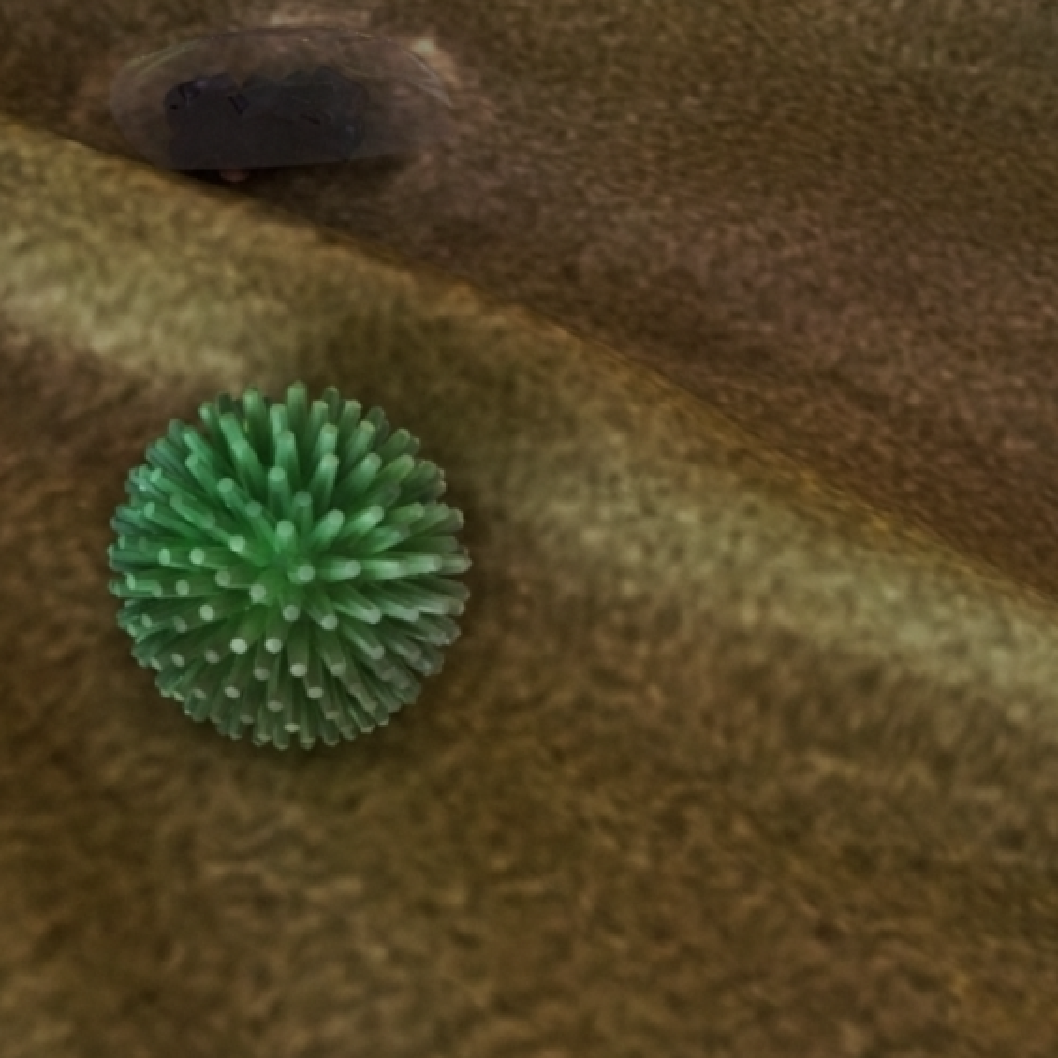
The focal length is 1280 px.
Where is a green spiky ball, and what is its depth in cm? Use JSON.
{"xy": [221, 577], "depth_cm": 12.2}
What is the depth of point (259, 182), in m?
0.200
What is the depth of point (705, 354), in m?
0.195
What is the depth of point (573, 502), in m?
0.161
